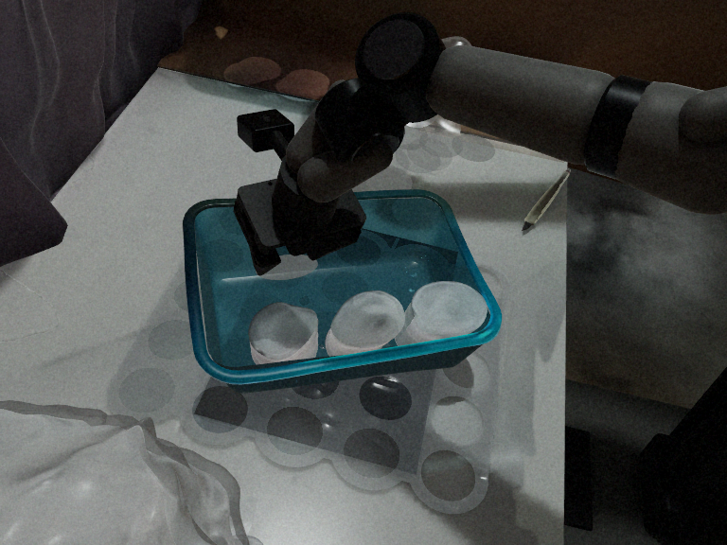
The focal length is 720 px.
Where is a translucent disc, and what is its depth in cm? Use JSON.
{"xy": [442, 155], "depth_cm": 97.2}
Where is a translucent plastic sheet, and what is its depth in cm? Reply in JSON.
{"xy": [318, 425], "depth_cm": 67.1}
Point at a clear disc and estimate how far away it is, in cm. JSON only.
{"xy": [470, 143], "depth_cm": 101.9}
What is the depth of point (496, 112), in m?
0.482
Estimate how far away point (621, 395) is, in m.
1.448
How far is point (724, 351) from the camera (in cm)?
183.0
